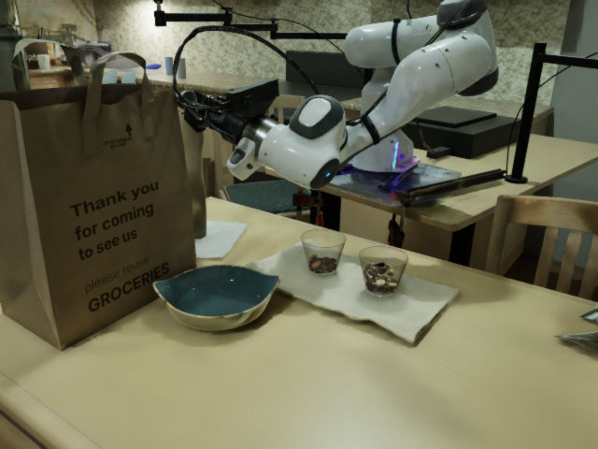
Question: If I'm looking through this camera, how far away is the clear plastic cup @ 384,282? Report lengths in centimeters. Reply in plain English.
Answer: Around 90.7 cm.

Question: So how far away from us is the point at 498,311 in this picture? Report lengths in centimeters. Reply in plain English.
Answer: 90.0 cm.

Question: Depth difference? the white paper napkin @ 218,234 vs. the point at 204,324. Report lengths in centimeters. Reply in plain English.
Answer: The white paper napkin @ 218,234 is farther by 38.3 cm.

